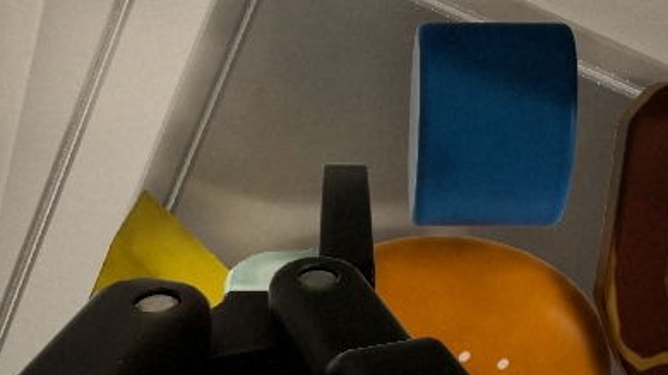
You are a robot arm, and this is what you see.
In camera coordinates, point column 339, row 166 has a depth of 16.2 cm.
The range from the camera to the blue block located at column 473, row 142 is 19.1 cm.
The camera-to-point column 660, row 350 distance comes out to 21.3 cm.
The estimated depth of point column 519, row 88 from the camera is 18.9 cm.
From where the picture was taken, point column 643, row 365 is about 21.4 cm away.
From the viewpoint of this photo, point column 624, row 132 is 20.8 cm away.
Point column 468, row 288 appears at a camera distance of 21.2 cm.
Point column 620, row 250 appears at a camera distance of 20.9 cm.
